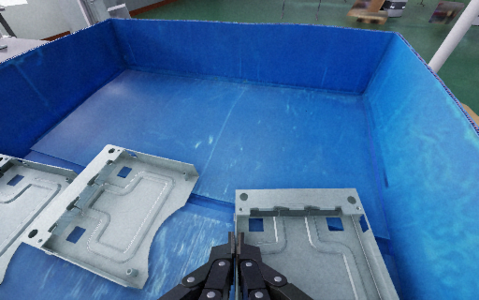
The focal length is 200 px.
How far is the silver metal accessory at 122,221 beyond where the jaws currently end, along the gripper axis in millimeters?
27 mm
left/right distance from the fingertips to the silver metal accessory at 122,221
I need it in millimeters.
Left: 115 mm
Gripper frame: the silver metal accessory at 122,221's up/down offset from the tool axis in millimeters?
Up: 8 mm
